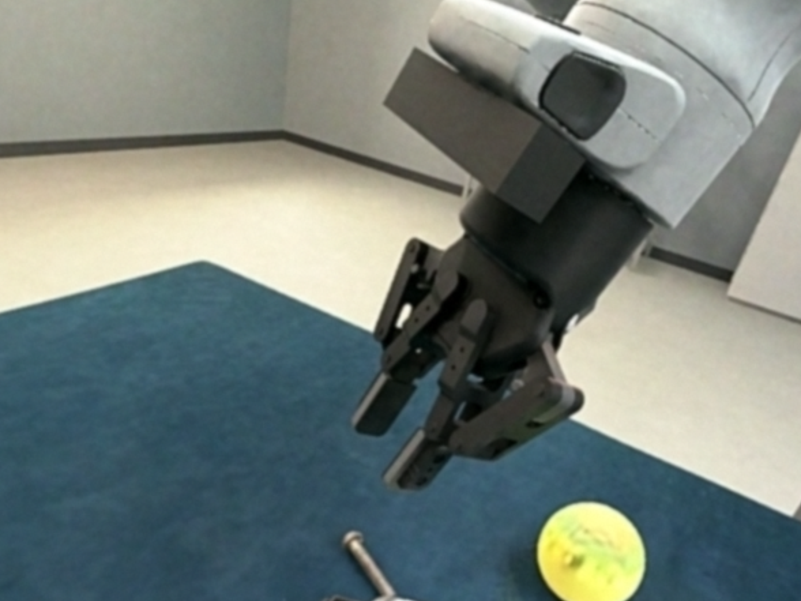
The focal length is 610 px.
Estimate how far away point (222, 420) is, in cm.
50.9
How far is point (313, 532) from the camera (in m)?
0.420
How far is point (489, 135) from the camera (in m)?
0.200
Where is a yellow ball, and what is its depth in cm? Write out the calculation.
Position in the image: (593, 543)
Edge pixels: (538, 556), (644, 556)
Size in pixels = 644 - 538 = 106 px
Real size: about 6.6 cm
Depth = focal length * real size / size in pixels = 610 * 6.6 / 106 = 38.0 cm
